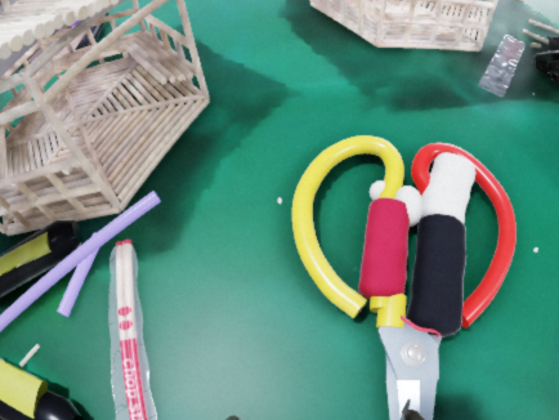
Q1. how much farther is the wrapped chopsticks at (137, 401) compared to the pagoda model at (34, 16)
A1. 1.3 inches.

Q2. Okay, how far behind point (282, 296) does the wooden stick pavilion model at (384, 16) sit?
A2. 2.7 inches.

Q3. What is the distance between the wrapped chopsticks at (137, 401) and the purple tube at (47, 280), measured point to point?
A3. 3.2 inches.

